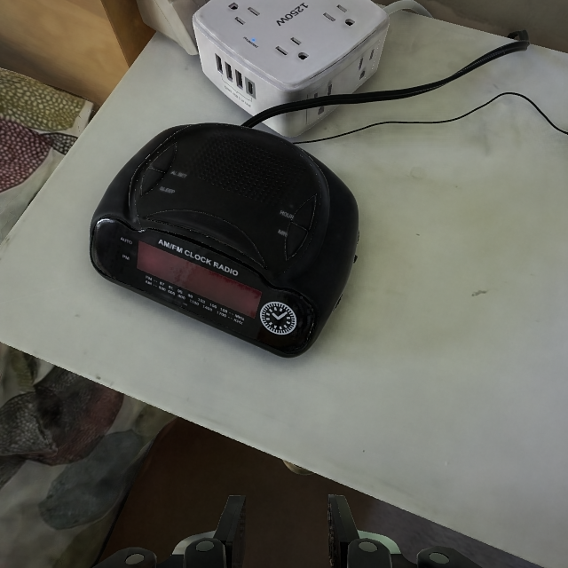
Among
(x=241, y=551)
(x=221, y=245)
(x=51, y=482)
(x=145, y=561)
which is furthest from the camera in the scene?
(x=51, y=482)

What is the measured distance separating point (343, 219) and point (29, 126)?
0.32 metres

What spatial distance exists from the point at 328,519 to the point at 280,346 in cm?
7.8

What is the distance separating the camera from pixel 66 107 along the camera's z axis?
357 millimetres

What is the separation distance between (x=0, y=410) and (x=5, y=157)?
28.5cm

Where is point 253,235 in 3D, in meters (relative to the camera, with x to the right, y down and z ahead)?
(-0.014, -0.023, 0.181)

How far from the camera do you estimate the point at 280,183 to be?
195mm

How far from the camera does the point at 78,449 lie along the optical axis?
1.675ft

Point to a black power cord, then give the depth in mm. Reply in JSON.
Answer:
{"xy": [434, 85], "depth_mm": 235}

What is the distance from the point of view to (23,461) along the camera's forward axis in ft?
1.54

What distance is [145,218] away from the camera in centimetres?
18.7

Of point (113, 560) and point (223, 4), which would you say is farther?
point (223, 4)

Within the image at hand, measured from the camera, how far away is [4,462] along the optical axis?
18.08 inches

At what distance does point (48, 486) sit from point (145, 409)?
5.76 inches

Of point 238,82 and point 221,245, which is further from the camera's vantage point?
point 238,82

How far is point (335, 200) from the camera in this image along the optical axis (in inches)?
7.71

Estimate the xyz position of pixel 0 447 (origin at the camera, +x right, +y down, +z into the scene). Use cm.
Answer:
(-32.1, 18.5, 43.4)

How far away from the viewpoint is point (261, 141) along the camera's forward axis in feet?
0.69
